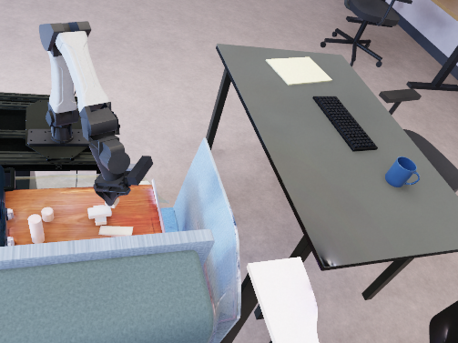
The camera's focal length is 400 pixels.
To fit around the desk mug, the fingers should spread 0.11 m.
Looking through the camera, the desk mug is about 1.50 m away.
